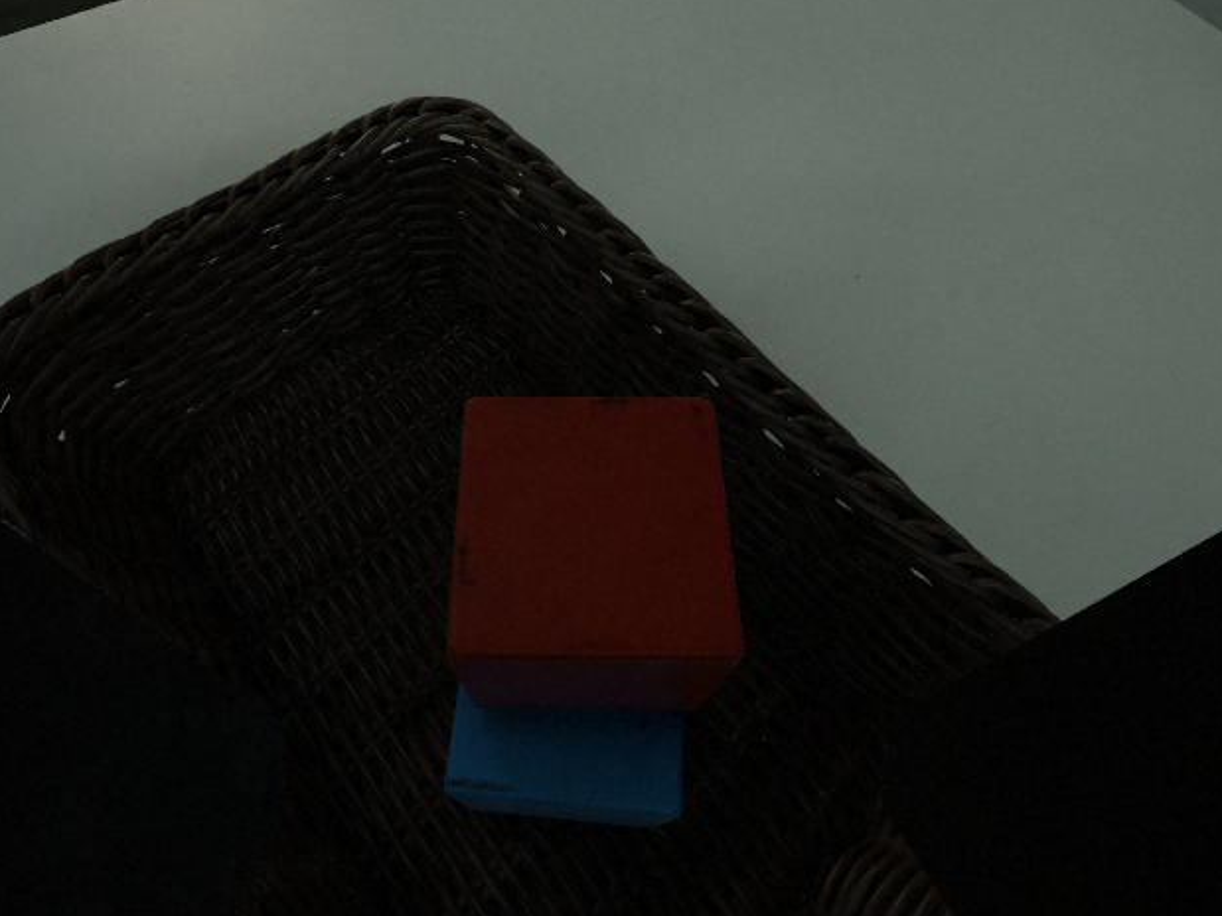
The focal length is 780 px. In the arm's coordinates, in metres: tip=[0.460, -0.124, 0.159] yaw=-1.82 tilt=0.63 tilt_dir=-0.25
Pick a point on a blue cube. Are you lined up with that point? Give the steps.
Blue cube: pixel (579, 772)
Going straight down, the gripper lands at: (572, 787)
Error right in the picture ≈ 0.001 m
Error up in the picture ≈ 0.002 m
Picture right, in the arm's axes = (cos(yaw), sin(yaw)) = (cos(-1.82), sin(-1.82)) = (-0.247, -0.969)
Picture up, in the arm's axes = (-sin(yaw), cos(yaw)) = (0.969, -0.247)
Move = error right × picture right + error up × picture up = 0.001 × (-0.247, -0.969) + 0.002 × (0.969, -0.247) = (0.002, -0.001) m
New position = tip + move = (0.460, -0.124) + (0.002, -0.001) = (0.462, -0.125) m
Distance to move = √(0.002² + (-0.001)²) = 0.002 m
Lined up (within 0.02 m)? 0.002 < 0.02, so yes
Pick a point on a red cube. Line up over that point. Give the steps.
Red cube: pixel (593, 583)
Going straight down, the gripper lands at: (572, 787)
Error right in the picture ≈ 0.003 m
Error up in the picture ≈ 0.030 m
Picture right, in the arm's axes = (cos(yaw), sin(yaw)) = (cos(-1.82), sin(-1.82)) = (-0.247, -0.969)
Picture up, in the arm's axes = (-sin(yaw), cos(yaw)) = (0.969, -0.247)
Move = error right × picture right + error up × picture up = 0.003 × (-0.247, -0.969) + 0.030 × (0.969, -0.247) = (0.028, -0.010) m
New position = tip + move = (0.460, -0.124) + (0.028, -0.010) = (0.488, -0.134) m
Distance to move = √(0.028² + (-0.010)²) = 0.030 m
Lined up to begin with (within 0.02 m)? 0.030 ≥ 0.02, so no
